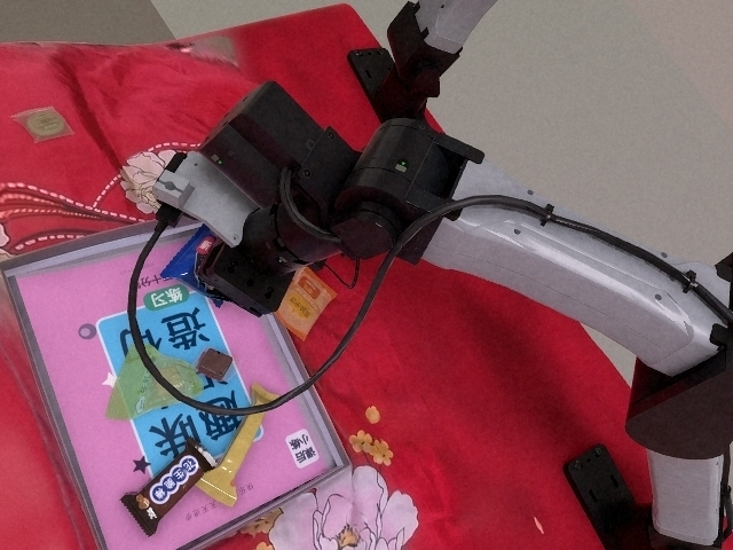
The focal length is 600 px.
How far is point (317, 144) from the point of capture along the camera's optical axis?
0.392m

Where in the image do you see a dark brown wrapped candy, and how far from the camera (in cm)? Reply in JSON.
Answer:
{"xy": [214, 367], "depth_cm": 58.7}

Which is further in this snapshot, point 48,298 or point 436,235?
point 48,298

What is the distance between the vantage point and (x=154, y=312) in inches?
23.87

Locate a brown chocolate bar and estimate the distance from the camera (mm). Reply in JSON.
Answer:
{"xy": [149, 513], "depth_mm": 515}

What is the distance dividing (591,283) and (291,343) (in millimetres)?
342

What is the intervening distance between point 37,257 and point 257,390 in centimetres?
24.6

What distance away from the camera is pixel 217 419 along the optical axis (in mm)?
586

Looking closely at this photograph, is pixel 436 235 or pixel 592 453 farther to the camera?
pixel 592 453

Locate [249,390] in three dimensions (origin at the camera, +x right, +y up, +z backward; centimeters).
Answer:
(-12.0, -11.8, -61.0)

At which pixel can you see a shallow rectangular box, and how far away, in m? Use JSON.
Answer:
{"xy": [57, 253], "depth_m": 0.581}

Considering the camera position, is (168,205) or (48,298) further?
(48,298)

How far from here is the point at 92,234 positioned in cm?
58.5

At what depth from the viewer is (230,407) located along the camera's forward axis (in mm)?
596

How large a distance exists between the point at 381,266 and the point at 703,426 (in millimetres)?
232

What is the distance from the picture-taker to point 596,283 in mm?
354

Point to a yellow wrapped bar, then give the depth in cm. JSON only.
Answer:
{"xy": [247, 429], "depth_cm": 56.6}

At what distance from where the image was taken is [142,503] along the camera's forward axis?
51.6 centimetres

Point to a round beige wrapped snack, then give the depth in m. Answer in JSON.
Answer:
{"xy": [42, 119], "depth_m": 0.627}

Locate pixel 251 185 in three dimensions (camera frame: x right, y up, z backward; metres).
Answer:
(-0.077, 0.060, -0.398)

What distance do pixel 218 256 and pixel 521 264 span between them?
0.236 meters

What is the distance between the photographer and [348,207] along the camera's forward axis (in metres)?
0.365
